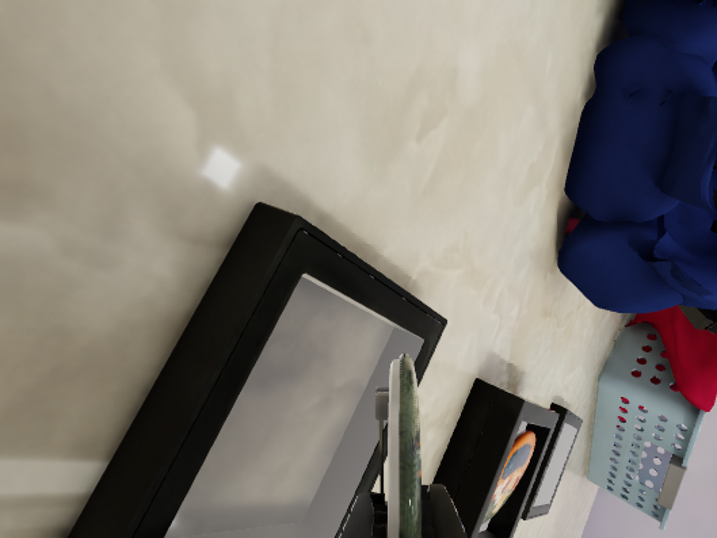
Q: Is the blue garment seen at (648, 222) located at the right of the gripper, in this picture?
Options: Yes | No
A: Yes
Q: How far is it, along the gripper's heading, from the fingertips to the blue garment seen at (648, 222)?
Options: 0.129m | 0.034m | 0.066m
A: 0.129m
